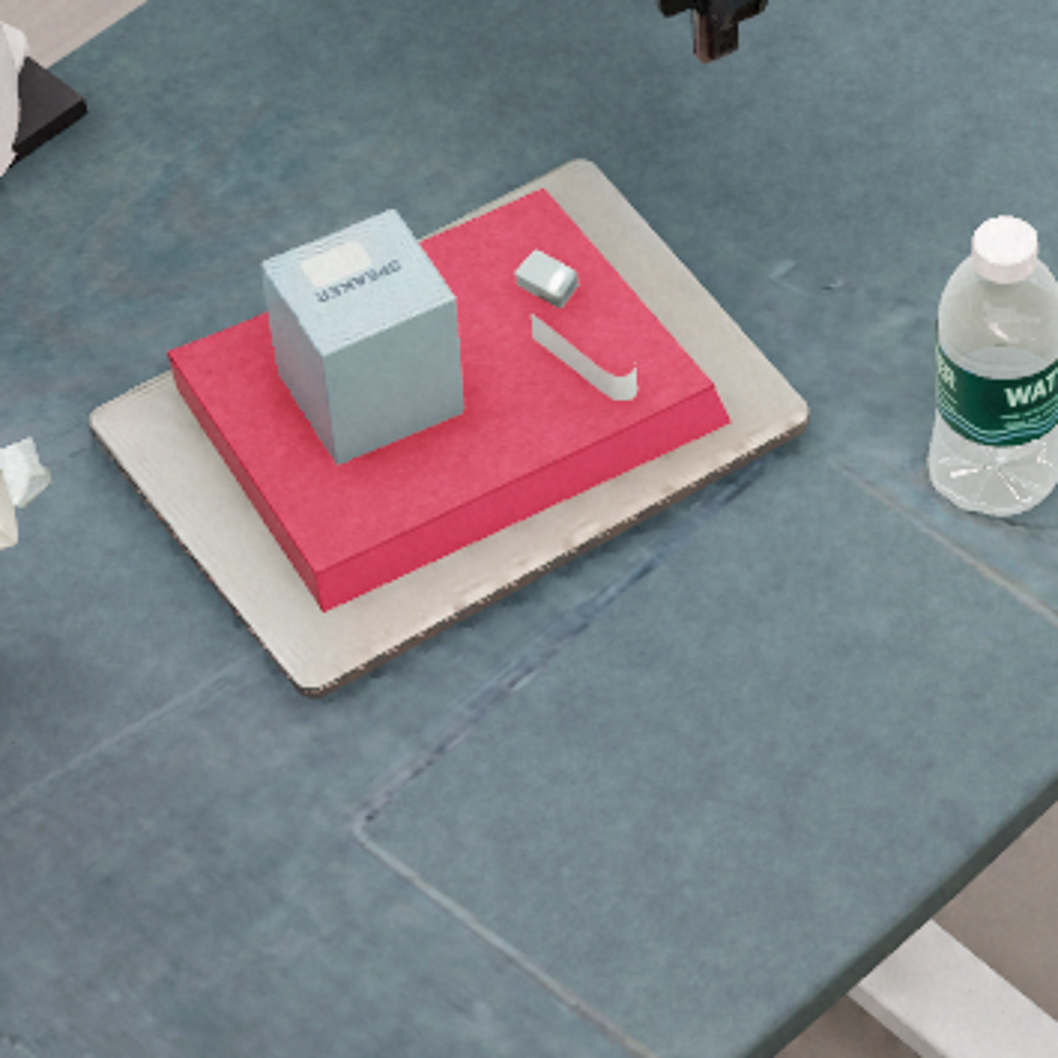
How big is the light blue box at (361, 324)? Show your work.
Physical size ≈ 10.7 cm
Opposite edges: (325, 236), (408, 436)
Size in pixels = √((408 - 325)² + (436 - 236)²) = 217 px
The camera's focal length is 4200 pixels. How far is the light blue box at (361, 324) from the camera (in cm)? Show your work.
Distance from the camera = focal length · physical size / size in pixels = 4200 · 10.7 / 217 = 207.1 cm
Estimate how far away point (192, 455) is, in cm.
209.7
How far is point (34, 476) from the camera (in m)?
1.93
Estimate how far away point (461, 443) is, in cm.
207.2
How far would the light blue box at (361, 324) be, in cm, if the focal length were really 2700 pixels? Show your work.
Distance from the camera = focal length · physical size / size in pixels = 2700 · 10.7 / 217 = 133.1 cm
